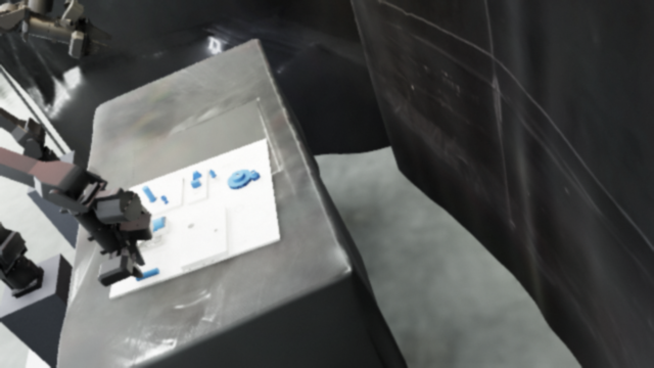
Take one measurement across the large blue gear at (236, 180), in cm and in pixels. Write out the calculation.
Real size ≈ 5.9 cm
Opposite edges: (227, 185), (250, 174)
Size in the image = sqrt((250 - 227)^2 + (185 - 174)^2) = 25 px
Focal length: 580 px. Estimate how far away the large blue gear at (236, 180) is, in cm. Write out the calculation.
Distance from the camera = focal length * real size / size in the image = 580 * 5.9 / 25 = 136.9 cm
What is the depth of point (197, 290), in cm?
117.1
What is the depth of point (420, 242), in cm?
209.6
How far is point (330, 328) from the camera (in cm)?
113.9
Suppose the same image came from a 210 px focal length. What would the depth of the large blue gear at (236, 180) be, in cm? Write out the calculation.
Distance from the camera = focal length * real size / size in the image = 210 * 5.9 / 25 = 49.6 cm
